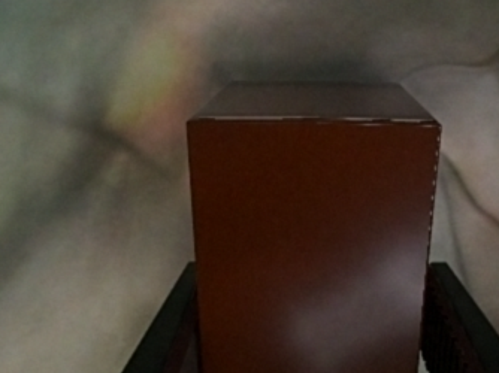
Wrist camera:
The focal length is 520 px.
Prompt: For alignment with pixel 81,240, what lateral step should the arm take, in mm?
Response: left: 67 mm

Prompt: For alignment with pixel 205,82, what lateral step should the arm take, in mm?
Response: left: 31 mm

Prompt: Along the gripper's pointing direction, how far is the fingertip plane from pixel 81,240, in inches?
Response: 0.4 in

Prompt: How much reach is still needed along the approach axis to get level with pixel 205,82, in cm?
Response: 1.8 cm

